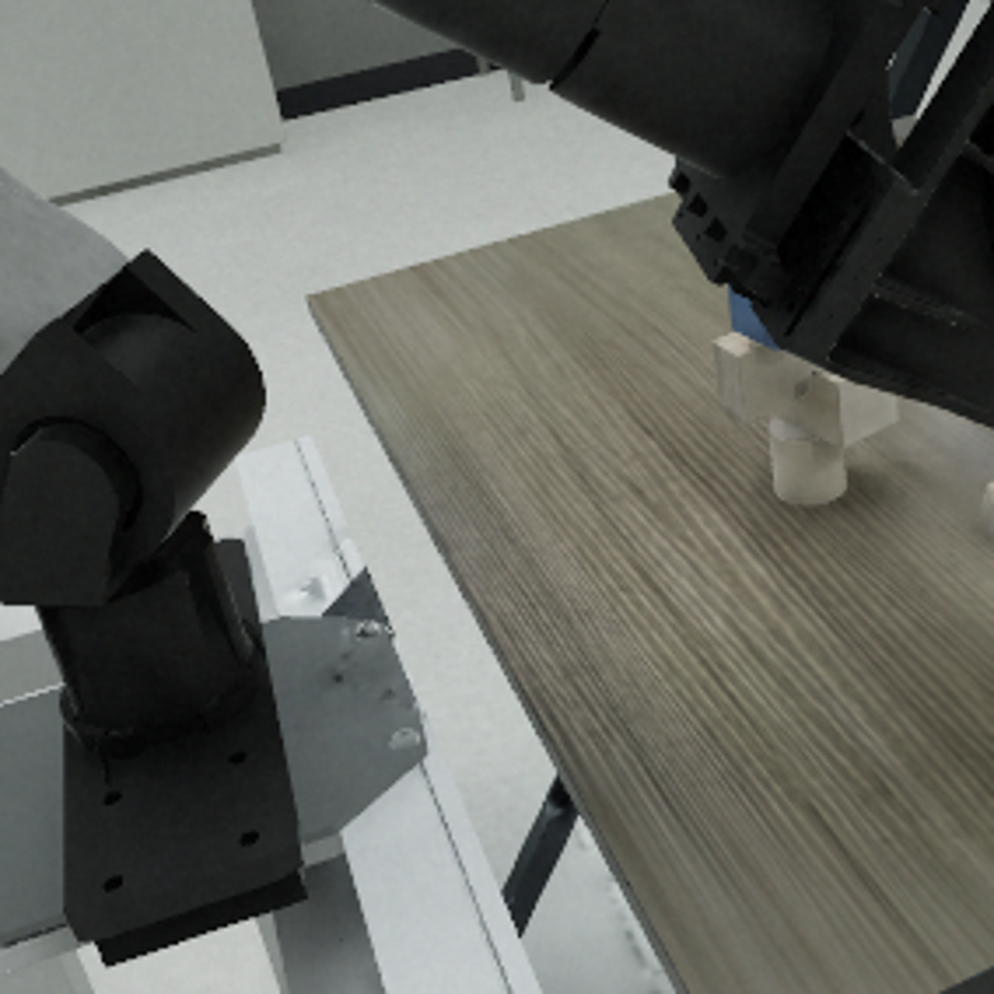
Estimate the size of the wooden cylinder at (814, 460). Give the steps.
Actual span ≈ 2.7 cm
Endpoints: (774, 460), (843, 460)
Span in the image = 843 - 774 = 69 px
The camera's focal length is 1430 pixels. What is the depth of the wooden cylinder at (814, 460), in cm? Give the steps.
Depth = focal length × actual span / span in the image = 1430 × 2.7 / 69 = 56.0 cm
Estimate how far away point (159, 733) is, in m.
0.470
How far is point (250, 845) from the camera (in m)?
0.419
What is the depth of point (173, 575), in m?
0.453
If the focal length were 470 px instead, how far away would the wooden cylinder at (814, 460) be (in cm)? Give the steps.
Depth = focal length × actual span / span in the image = 470 × 2.7 / 69 = 18.4 cm
